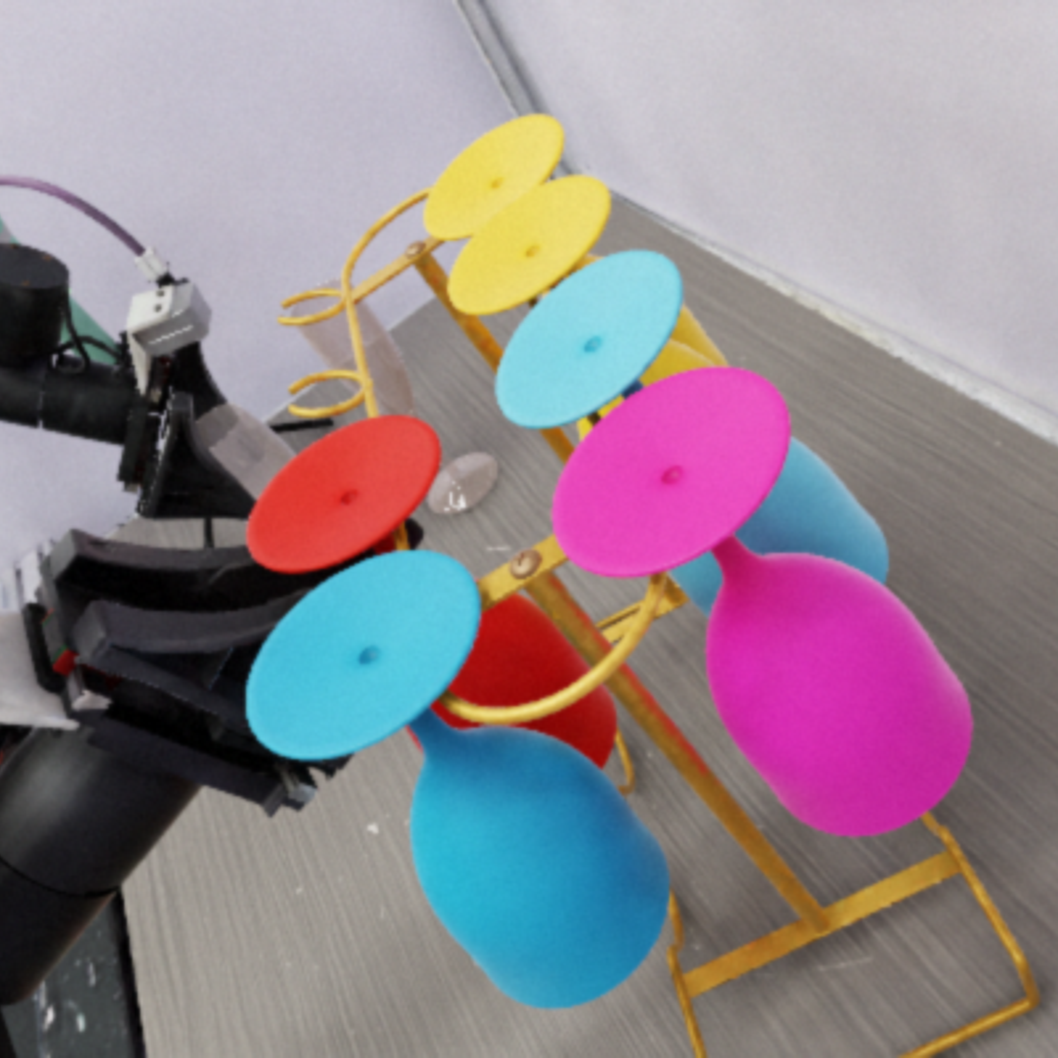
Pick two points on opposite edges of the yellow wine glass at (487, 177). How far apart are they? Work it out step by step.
Real size ≈ 7.5 cm
Edges: (425, 224), (560, 125)
Size in the image = √((560 − 425)² + (224 − 125)²) = 167 px
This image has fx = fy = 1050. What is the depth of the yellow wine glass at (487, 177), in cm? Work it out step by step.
Depth = focal length × real size ÷ size in the image = 1050 × 7.5 ÷ 167 = 47.2 cm
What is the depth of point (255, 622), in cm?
34.2
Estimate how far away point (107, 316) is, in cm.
110.4
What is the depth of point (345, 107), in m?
1.119
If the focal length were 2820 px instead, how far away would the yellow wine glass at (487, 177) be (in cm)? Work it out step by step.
Depth = focal length × real size ÷ size in the image = 2820 × 7.5 ÷ 167 = 126.6 cm
